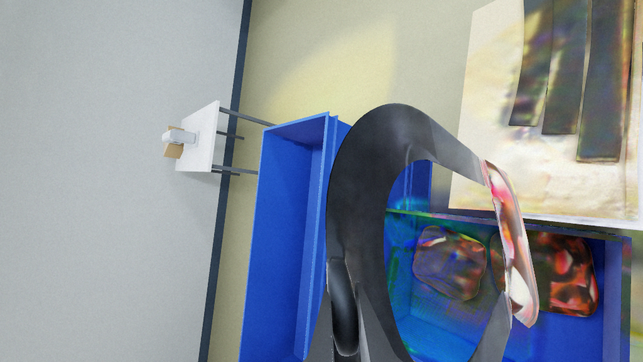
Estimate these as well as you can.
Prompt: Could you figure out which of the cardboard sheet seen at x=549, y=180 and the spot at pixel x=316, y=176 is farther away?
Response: The spot at pixel x=316, y=176

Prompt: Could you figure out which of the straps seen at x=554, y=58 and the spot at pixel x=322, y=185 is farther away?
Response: The spot at pixel x=322, y=185

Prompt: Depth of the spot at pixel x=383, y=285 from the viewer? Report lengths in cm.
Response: 13.5 centimetres

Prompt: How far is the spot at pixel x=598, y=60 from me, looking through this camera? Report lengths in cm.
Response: 51.6 centimetres

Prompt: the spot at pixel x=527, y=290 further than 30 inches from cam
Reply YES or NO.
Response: NO

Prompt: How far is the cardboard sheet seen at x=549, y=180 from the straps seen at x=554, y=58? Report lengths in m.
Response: 0.289 metres

